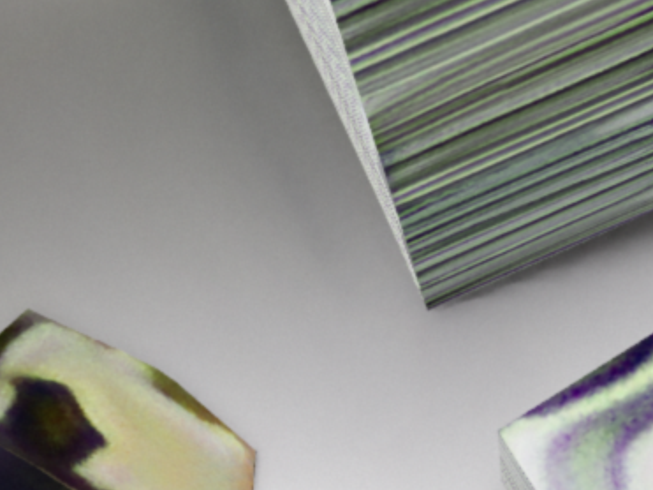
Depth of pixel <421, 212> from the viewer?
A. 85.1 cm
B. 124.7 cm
A. 85.1 cm
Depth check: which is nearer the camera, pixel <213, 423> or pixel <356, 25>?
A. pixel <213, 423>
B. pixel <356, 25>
B. pixel <356, 25>
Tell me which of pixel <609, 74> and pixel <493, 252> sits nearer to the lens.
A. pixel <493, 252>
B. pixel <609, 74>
B. pixel <609, 74>
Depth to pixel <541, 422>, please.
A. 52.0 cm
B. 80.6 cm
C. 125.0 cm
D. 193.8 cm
B. 80.6 cm
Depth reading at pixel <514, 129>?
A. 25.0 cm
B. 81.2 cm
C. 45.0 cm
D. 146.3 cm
B. 81.2 cm
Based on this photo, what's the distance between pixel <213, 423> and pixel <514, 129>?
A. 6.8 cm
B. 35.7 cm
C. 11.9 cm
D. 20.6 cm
D. 20.6 cm
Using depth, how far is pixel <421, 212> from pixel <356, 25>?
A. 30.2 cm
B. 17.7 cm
B. 17.7 cm
